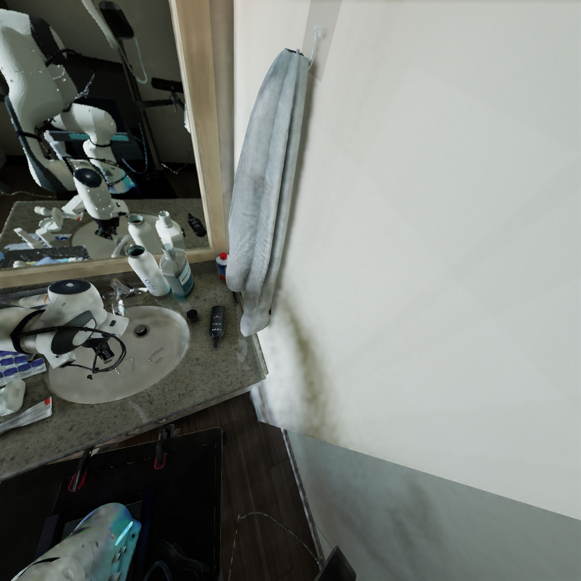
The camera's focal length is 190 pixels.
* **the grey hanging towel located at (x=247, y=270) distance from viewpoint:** 39cm.
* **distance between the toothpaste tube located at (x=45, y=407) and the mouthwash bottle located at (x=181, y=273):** 54cm.
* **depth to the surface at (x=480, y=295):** 11cm.
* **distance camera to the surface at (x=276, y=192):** 25cm.
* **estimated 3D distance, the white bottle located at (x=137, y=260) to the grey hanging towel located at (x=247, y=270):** 49cm.
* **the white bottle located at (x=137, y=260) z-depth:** 64cm.
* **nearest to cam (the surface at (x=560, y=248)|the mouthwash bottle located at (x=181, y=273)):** The surface at (x=560, y=248).
